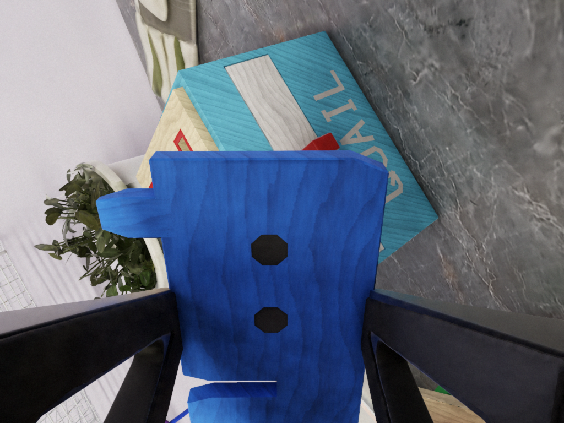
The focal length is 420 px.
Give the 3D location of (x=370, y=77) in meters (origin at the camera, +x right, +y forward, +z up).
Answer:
(0.066, 0.307, 0.099)

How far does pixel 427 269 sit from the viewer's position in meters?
0.345

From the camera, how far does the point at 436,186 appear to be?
0.997 feet

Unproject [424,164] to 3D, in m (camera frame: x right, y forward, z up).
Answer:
(0.104, 0.303, 0.034)

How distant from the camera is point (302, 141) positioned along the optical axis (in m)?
0.276

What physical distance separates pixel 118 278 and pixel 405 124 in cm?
33.6

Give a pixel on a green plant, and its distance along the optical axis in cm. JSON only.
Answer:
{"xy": [93, 181], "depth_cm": 50.8}

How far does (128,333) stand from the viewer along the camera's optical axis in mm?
69

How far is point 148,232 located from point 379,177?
0.163 ft

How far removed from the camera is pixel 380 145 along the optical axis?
1.009 feet

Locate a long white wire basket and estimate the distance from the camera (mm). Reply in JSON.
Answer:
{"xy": [93, 419], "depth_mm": 468}

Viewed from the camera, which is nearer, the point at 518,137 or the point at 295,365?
the point at 295,365

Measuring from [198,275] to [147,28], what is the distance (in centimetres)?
49.9

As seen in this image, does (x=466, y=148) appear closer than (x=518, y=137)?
No

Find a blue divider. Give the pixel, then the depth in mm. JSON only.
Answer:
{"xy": [273, 278], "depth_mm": 95}

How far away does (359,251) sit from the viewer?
0.301 feet

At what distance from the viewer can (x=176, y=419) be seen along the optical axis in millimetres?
478

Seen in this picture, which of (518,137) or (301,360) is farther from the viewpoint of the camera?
(518,137)

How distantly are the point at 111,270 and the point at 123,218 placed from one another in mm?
452

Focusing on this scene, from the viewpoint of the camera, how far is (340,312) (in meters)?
0.100
